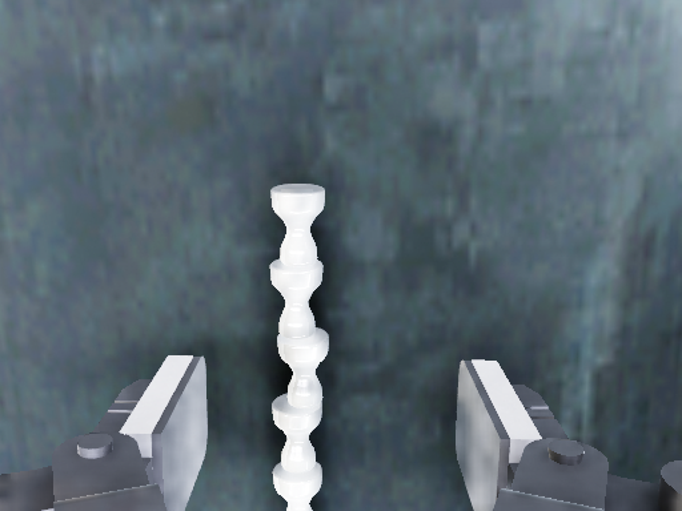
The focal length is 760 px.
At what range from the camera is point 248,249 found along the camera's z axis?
0.164m

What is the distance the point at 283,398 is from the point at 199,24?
81 millimetres

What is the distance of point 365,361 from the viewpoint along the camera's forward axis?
0.171 m

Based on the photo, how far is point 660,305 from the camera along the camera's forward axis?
0.551ft

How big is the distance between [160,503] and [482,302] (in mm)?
96

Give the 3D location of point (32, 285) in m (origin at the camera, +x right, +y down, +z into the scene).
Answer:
(-0.067, 0.007, 0.166)

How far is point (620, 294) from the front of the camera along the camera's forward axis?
0.167m

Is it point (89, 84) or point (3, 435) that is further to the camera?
point (3, 435)

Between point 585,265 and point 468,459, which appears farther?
point 585,265

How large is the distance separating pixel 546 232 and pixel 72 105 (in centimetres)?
10.2

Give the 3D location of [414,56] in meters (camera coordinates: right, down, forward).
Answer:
(0.015, -0.040, 0.154)

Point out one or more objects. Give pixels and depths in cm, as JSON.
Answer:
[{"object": "bulging rod", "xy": [292, 470], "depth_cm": 16.9}]

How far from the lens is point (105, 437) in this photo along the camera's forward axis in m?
0.112

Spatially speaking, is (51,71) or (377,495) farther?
(377,495)

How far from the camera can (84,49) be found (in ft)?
0.502

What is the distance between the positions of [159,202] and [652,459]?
0.126 m

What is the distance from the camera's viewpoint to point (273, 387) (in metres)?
0.172

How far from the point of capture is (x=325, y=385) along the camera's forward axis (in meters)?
0.172
